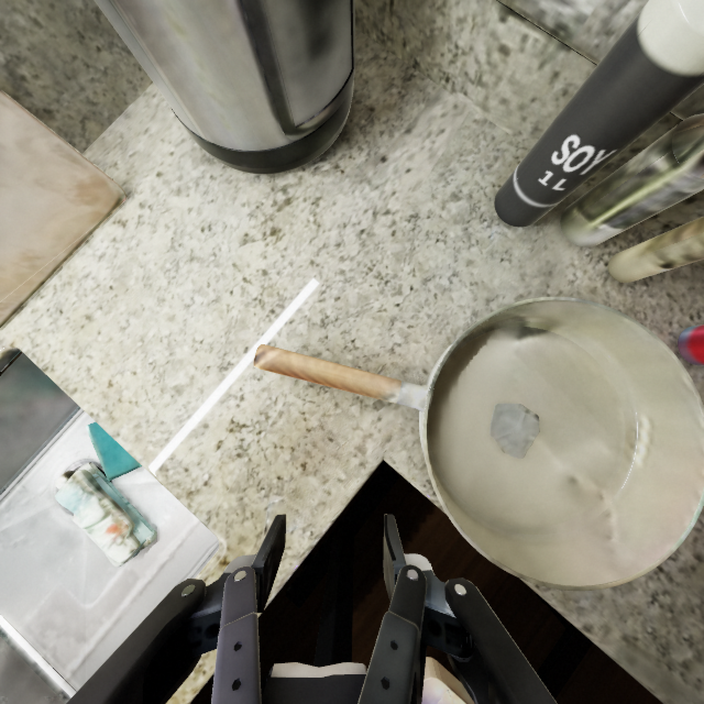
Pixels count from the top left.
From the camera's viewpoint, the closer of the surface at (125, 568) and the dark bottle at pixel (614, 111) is the dark bottle at pixel (614, 111).
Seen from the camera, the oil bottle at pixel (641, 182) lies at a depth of 210 millimeters.
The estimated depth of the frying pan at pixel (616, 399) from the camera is 266 millimeters.
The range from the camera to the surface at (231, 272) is 290 millimeters.
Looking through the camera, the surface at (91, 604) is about 406 millimeters away.
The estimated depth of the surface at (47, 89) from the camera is 256 millimeters.
